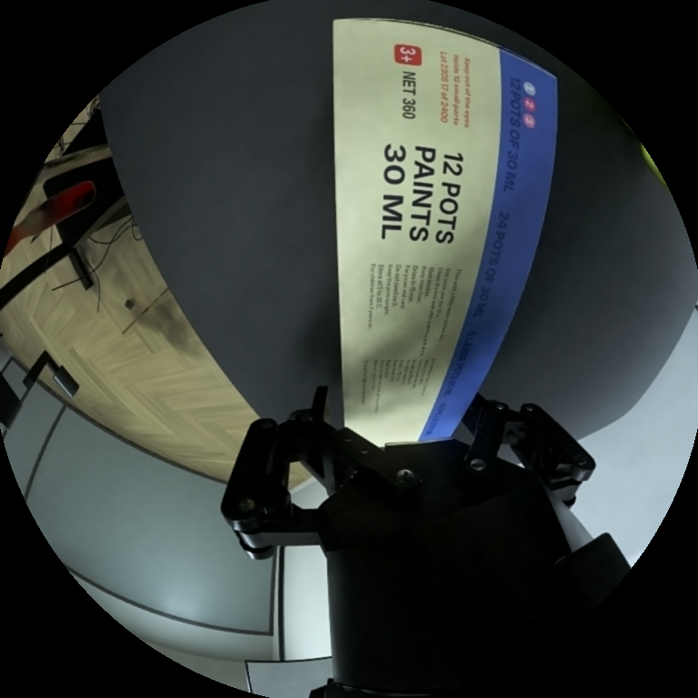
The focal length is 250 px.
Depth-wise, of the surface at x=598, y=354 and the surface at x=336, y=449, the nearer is the surface at x=336, y=449.
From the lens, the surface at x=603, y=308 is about 12.6 cm away.
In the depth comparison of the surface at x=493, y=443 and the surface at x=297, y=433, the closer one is the surface at x=493, y=443.
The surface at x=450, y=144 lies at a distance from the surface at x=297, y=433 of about 12.4 cm.
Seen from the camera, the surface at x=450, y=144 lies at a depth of 4.7 cm.
